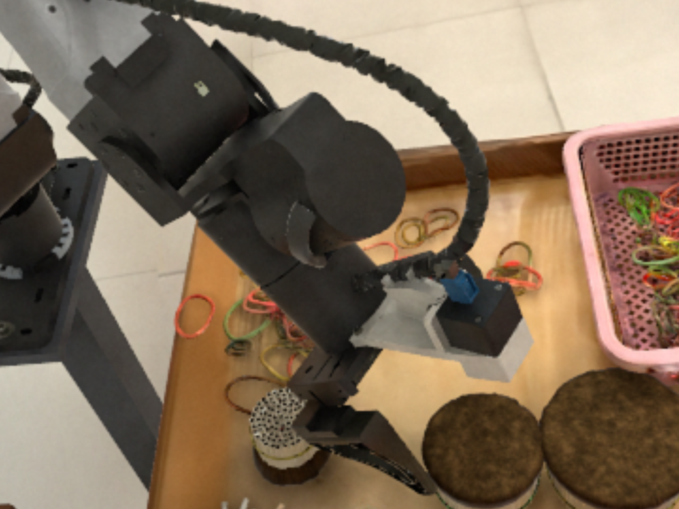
depth to the rubber bands at [674, 253]: 68.2 cm
the spot at pixel [595, 417] depth estimate: 58.2 cm
camera depth of the spot at pixel [612, 508]: 54.9 cm
the spot at pixel [93, 287] depth estimate: 87.0 cm
the spot at pixel [625, 451] camera depth: 56.5 cm
the spot at pixel [347, 200] observed depth: 45.2 cm
camera range to the spot at pixel [212, 63]: 50.7 cm
